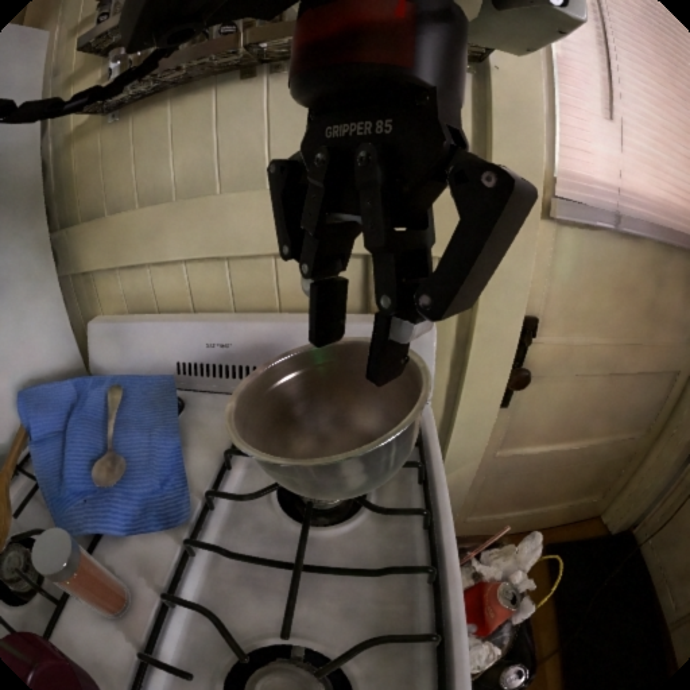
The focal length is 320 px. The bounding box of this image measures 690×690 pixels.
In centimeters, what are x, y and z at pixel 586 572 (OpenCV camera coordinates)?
(96.2, 90.3, 78.6)

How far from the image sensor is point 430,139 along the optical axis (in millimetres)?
89

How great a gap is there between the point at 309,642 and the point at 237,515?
0.516 feet

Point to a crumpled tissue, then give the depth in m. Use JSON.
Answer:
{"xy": [492, 558], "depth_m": 0.425}

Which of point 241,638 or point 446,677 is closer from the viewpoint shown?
point 446,677

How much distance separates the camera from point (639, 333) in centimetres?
59.4

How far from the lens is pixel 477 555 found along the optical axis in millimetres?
500

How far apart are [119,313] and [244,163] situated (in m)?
0.403

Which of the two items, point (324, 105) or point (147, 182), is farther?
point (147, 182)

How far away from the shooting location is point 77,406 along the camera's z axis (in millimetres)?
325

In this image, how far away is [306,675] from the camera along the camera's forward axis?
142 mm

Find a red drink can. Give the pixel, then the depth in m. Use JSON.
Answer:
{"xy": [479, 599], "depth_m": 0.377}

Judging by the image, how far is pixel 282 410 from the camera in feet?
1.096

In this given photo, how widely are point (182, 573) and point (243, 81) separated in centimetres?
60.5

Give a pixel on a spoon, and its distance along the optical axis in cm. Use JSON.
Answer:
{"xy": [104, 479], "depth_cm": 24.5}

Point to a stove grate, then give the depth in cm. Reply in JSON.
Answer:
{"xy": [423, 479], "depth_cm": 31.1}

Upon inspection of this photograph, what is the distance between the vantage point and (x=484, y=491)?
90.3 centimetres

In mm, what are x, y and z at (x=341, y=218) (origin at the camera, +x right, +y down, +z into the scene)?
(-1, -55, 133)

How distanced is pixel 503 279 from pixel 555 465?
2.478 ft

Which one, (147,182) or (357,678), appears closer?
(357,678)

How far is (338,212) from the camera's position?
0.133 metres
